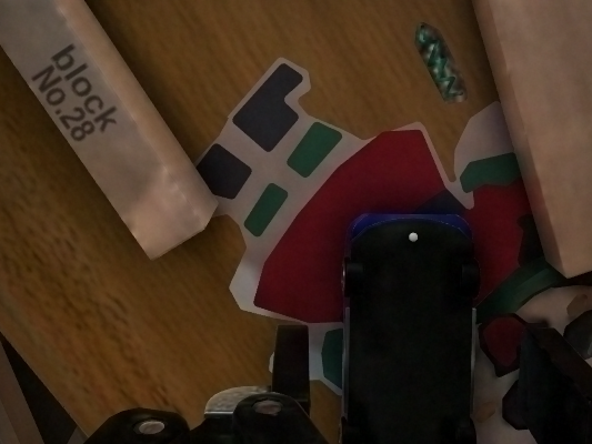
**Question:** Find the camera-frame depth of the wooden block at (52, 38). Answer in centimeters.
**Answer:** 14.3

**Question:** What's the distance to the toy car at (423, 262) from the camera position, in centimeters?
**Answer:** 16.9

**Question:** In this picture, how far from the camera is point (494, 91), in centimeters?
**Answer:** 17.1

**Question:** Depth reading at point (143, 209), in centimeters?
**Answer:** 15.1

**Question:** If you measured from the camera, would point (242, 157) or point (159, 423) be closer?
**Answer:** point (159, 423)

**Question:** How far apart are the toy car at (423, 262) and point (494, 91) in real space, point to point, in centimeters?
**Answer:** 4.5

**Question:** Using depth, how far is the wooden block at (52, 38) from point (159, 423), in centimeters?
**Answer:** 8.1

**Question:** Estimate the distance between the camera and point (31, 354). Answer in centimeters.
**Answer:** 18.7

